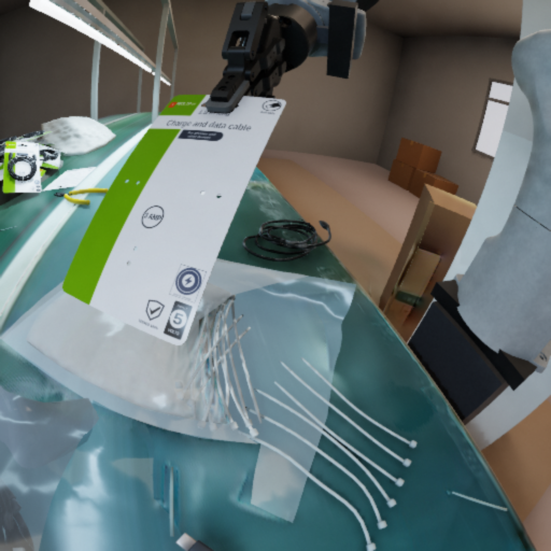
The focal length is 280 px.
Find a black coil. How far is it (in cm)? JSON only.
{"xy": [284, 242], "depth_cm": 32.0}
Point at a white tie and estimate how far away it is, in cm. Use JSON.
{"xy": [413, 443], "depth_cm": 15.5}
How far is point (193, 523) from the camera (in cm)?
10.5
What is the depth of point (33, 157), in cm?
45.2
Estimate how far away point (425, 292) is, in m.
1.00
